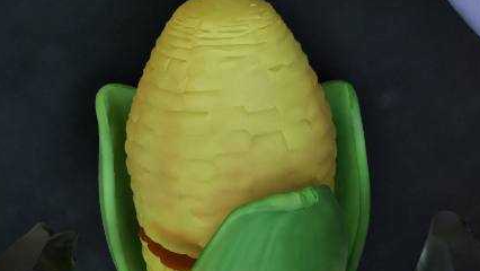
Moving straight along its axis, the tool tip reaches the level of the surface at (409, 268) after 1.2 inches.
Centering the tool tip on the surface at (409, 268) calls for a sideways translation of 1.6 inches to the right.
